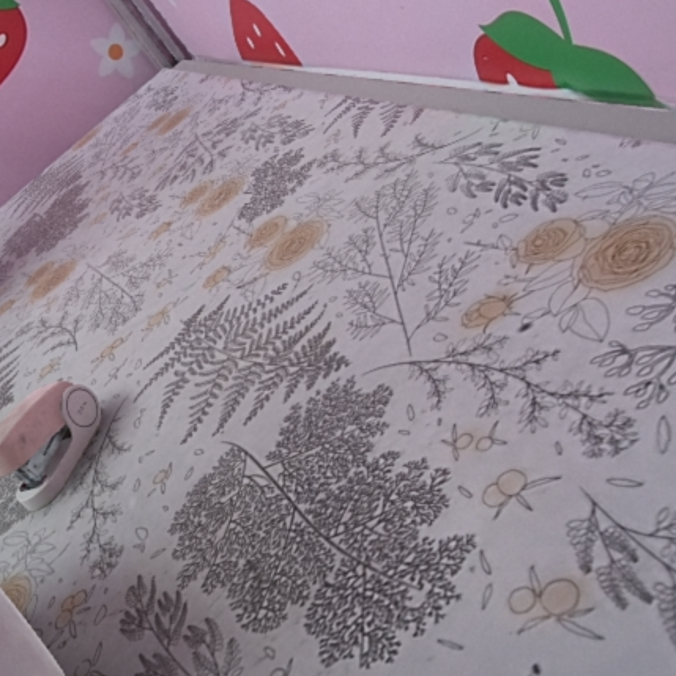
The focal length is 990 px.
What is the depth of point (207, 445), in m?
0.435
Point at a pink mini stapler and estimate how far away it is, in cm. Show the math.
Position in the image: (51, 412)
Edge pixels: (14, 474), (94, 393)
Size in the image = sqrt((94 - 14)^2 + (474 - 393)^2) = 114 px
Actual size ≈ 5.8 cm
Depth = focal length * actual size / size in the image = 990 * 5.8 / 114 = 50.4 cm
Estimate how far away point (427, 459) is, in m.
0.337
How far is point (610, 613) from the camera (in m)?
0.250
